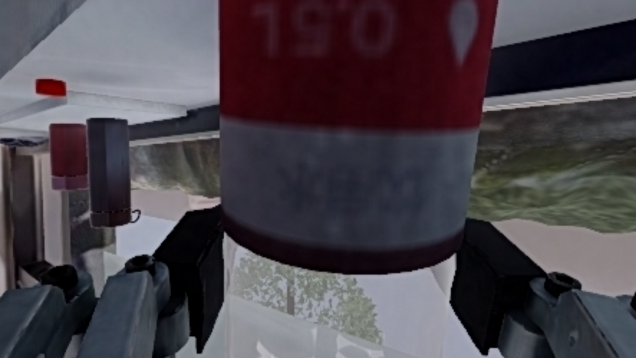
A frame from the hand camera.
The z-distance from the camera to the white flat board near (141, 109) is 52cm.
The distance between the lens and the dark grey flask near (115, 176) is 59cm.
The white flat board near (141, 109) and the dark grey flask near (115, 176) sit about 15cm from each other.
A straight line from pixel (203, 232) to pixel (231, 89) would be 4cm long.
